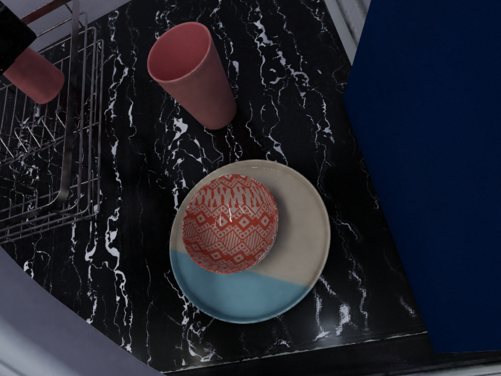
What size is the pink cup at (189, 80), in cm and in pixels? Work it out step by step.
Physical span ≈ 13.7 cm
Edges: (170, 29), (208, 128)
Apparent span = sqrt((208 - 170)^2 + (128 - 29)^2) = 106 px
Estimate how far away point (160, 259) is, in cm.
48.0
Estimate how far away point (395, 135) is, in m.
0.324
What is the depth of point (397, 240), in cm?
36.0
